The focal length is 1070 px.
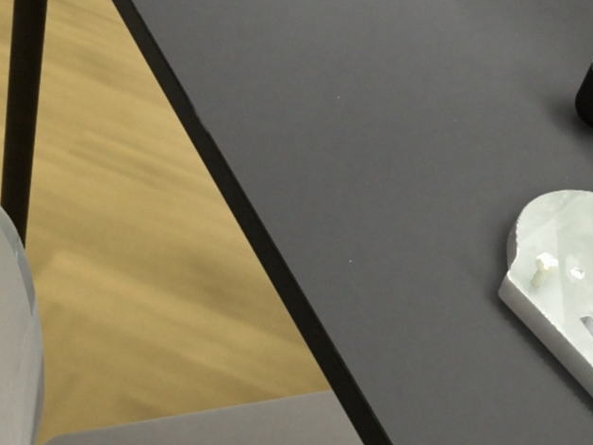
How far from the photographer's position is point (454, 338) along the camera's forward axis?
71.4 cm

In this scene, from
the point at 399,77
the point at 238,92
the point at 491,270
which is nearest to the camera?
the point at 491,270

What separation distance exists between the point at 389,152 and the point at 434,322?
0.173m

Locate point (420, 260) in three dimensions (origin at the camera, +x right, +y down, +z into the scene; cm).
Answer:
(8.9, 2.7, 76.1)

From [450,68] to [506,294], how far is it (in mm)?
277

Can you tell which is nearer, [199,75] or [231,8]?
[199,75]

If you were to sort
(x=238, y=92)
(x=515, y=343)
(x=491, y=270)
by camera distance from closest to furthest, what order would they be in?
(x=515, y=343), (x=491, y=270), (x=238, y=92)

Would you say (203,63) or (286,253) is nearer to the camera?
(286,253)

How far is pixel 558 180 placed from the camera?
2.838 feet

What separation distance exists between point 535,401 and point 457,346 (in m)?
0.061

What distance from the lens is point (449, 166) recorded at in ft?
2.773

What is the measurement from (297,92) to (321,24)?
0.356 ft

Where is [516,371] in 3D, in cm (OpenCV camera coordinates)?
(14.5, 9.9, 70.6)

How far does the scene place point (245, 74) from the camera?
0.870 metres

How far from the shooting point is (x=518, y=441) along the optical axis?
66.5 centimetres

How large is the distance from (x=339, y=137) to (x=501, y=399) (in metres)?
0.256

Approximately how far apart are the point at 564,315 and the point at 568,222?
9.8 cm

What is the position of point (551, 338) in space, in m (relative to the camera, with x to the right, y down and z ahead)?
(0.173, 0.079, 0.720)

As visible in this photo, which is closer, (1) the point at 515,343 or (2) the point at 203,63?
(1) the point at 515,343

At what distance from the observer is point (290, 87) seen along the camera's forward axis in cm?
87.2

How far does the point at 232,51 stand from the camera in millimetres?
889

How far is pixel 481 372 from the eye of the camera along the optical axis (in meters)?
0.698

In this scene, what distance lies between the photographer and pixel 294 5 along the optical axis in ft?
3.154
